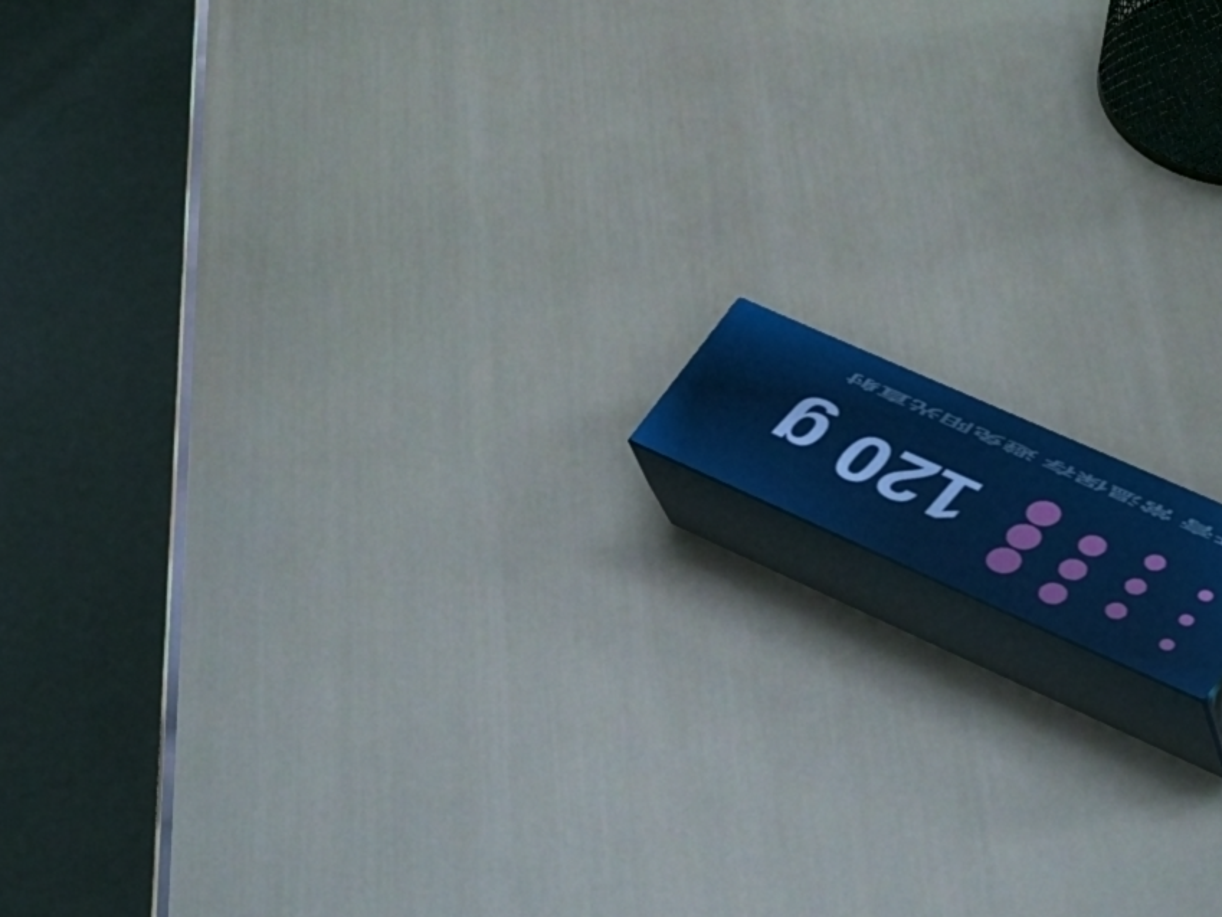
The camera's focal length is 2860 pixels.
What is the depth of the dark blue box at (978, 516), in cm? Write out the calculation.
Physical size ≈ 6.1 cm
Endpoints: (922, 639), (1023, 419)
Apparent size = √((1023 − 922)² + (639 − 419)²) = 242 px
Distance from the camera = focal length × physical size ÷ apparent size = 2860 × 6.1 ÷ 242 = 72.1 cm
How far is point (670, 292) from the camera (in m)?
0.80
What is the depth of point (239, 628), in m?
0.73
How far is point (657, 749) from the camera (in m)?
0.71
